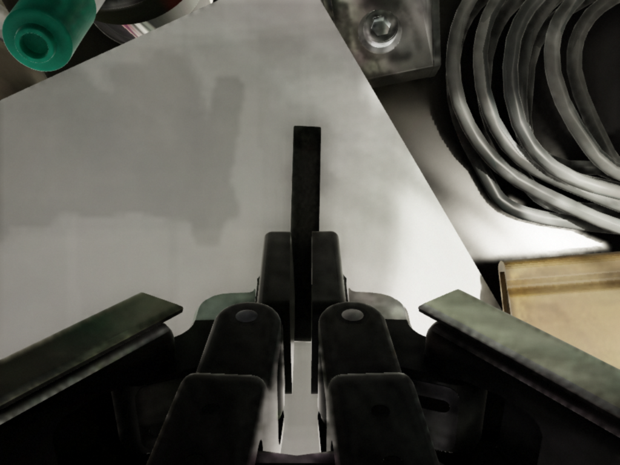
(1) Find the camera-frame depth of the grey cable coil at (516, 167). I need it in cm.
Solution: 22.8 cm.
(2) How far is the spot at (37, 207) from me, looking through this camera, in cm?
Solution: 18.7 cm.
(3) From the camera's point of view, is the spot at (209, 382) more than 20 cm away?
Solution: No.
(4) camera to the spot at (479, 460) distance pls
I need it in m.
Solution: 0.106 m.
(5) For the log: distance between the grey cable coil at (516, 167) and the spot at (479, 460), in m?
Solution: 0.146 m.
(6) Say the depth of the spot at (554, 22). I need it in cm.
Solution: 20.8 cm.
